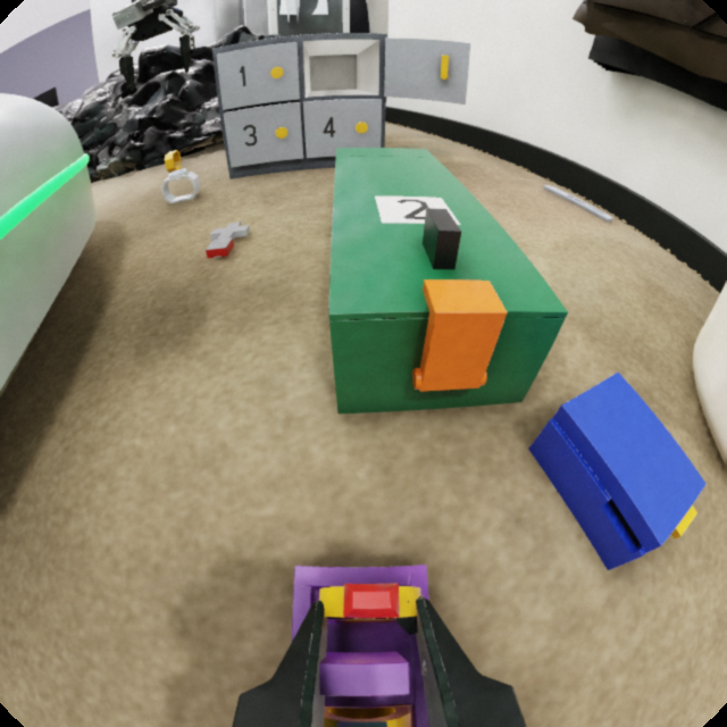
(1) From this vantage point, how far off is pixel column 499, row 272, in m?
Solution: roughly 0.128 m
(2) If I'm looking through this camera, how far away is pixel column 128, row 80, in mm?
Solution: roughly 300 mm
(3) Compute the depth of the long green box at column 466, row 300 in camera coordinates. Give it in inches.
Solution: roughly 4.1 in
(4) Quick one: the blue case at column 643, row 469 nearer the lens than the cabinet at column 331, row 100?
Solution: yep
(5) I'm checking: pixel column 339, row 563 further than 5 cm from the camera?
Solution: yep
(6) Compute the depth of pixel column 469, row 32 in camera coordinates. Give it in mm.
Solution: roughly 413 mm
